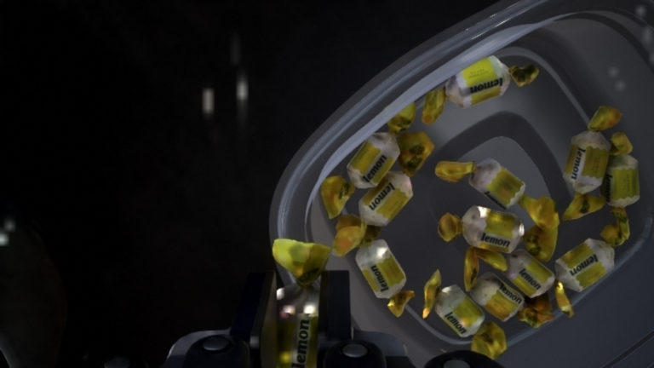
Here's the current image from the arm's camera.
Which way should you move, and how far in each direction, so you point directly at the sweet at [496, 76]? (Unit: centimeters) Roughly is fine.
Answer:
7 cm right and 4 cm up in the gripper frame.
If I wanted my jaws lined up with the yellow wrapped sweet at [383, 262], how far would I slide sideways? (Unit: centimeters) Roughly is fine.
Answer:
Approximately 3 cm right.
Can you tell how far the yellow wrapped sweet at [383, 262] is from the camera? (Unit: centimeters) Roughly is fine.
Answer:
Around 32 cm.
how far is the sweet at [496, 76] in front of gripper along the direction its pointing
(Unit: centimeters) Roughly is fine.
Answer:
The sweet at [496, 76] is 13 cm ahead.
